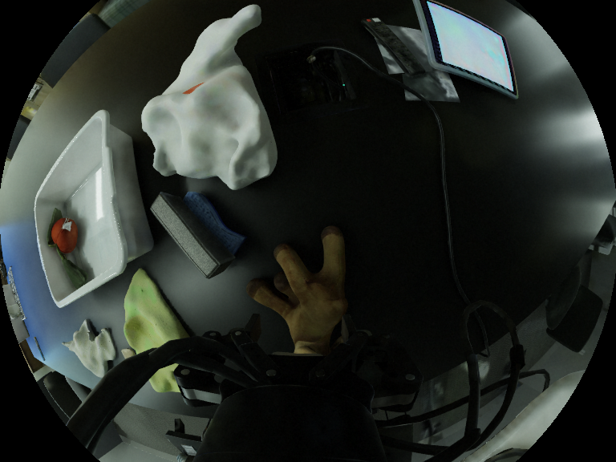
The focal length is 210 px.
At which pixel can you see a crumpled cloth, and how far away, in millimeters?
(95,347), 291 millimeters

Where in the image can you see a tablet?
(463, 53)

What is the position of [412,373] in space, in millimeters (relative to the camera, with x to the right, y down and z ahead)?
(58, 79, 91)

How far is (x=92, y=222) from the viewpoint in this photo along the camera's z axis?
0.958 ft

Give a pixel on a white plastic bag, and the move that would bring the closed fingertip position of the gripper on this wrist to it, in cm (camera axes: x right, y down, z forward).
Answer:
[208,129], offset (-10.7, -20.2, 0.9)

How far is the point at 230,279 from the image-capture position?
0.30 m

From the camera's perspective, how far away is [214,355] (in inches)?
5.16

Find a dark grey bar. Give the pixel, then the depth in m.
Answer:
(411, 70), 0.266 m

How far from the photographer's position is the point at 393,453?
279mm

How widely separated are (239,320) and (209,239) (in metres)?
0.15

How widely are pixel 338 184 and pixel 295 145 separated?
0.08 metres

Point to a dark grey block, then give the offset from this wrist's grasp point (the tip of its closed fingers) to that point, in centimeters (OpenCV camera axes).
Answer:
(180, 213), offset (-14.7, -10.7, 2.8)

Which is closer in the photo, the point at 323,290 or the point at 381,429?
the point at 323,290

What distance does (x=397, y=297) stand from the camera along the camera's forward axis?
30.8 centimetres

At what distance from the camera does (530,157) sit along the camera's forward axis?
0.29 meters

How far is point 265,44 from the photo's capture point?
278mm

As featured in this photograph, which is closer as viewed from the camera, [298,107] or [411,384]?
[411,384]

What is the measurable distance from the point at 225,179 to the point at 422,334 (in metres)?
0.40

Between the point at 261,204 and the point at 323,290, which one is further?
the point at 261,204

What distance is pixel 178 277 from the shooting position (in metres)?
0.30

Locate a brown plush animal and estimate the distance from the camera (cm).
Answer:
(311, 291), 22.9 cm

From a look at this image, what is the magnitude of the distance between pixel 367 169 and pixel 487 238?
10.62 inches

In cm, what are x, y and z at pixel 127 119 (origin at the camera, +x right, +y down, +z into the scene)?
(-36.7, -22.6, 28.4)
